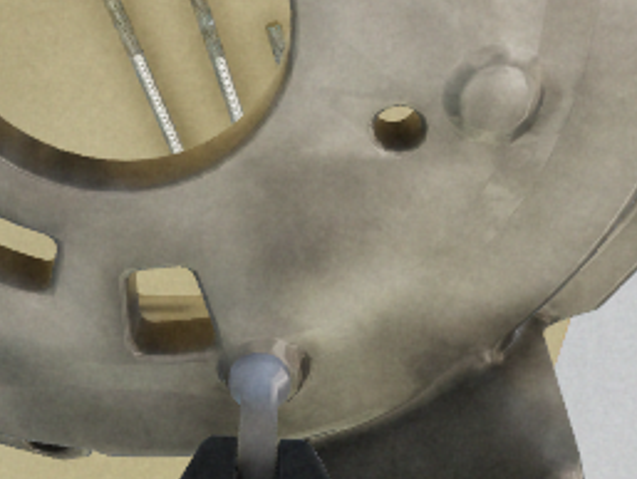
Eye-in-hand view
If I'm looking through this camera, how far away is the spot at (132, 232) (cm)? Roughly 11.0 cm.
Quick one: depth of the spot at (28, 321) (cm)? Roughly 11.6 cm.
Can you tell how far the through bolt seen at (226, 88) is from the camera (cm)? Roughly 30.3 cm.
